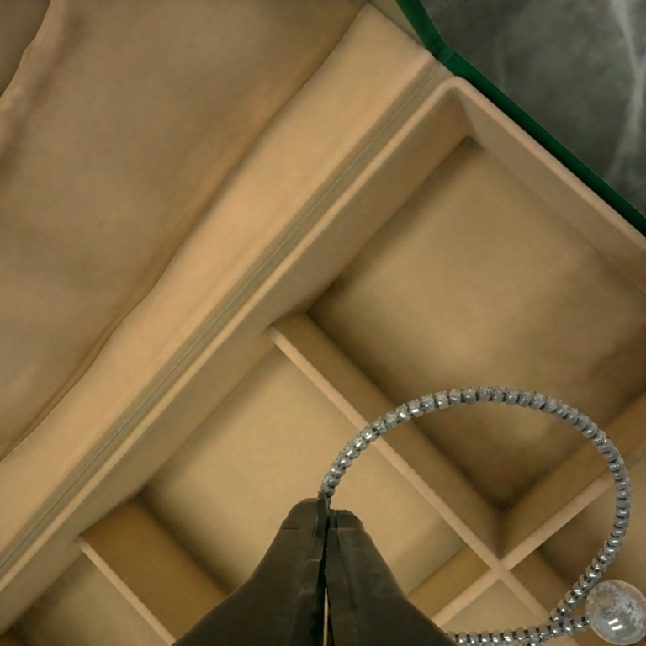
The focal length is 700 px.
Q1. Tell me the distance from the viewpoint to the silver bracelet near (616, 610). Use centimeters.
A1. about 12.5 centimetres

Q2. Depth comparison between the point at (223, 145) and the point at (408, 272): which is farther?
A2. the point at (408, 272)

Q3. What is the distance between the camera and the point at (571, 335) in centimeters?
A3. about 18.5 centimetres

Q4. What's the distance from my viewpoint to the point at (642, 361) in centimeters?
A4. about 18.1 centimetres

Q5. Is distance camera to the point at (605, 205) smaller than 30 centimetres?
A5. yes

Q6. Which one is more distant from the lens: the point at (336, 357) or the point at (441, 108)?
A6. the point at (336, 357)

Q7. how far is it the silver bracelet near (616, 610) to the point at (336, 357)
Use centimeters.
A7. about 9.2 centimetres

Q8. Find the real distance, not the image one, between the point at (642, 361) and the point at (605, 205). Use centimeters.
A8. about 7.2 centimetres

